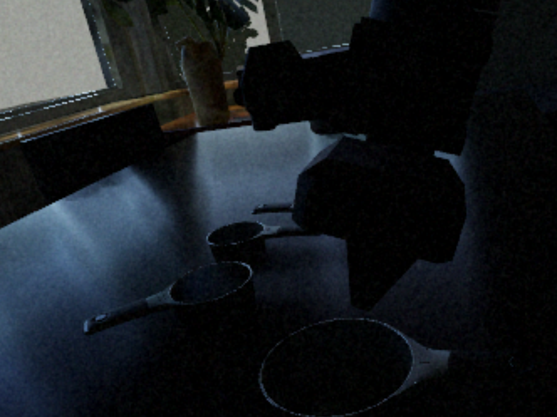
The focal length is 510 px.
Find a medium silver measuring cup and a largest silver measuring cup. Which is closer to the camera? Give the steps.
Medium silver measuring cup: at (217, 302), depth ≈ 40.4 cm
Largest silver measuring cup: at (319, 370), depth ≈ 32.7 cm
Compare the depths: 32.7 < 40.4
Closer to the camera: largest silver measuring cup
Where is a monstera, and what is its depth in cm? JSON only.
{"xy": [200, 54], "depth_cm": 153.6}
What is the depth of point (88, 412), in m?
0.352
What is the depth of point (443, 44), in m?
0.214
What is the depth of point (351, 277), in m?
0.262
